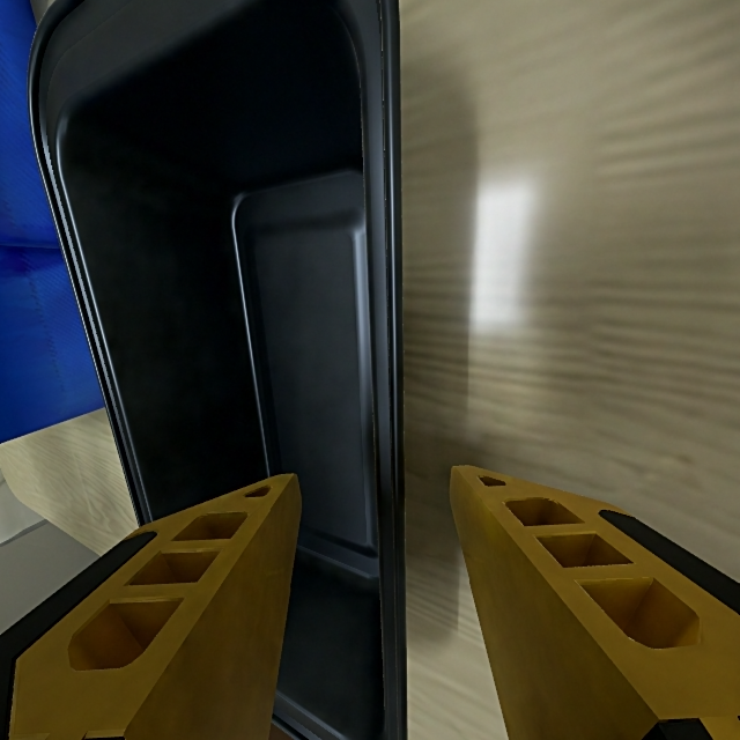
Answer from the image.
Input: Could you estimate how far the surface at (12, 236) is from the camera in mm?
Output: About 167 mm from the camera.
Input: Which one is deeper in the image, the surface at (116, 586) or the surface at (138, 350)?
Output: Probably the surface at (138, 350).
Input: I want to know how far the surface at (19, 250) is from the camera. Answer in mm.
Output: Estimated at 169 mm.
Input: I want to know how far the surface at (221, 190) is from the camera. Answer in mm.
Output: The camera is 136 mm from the surface at (221, 190).
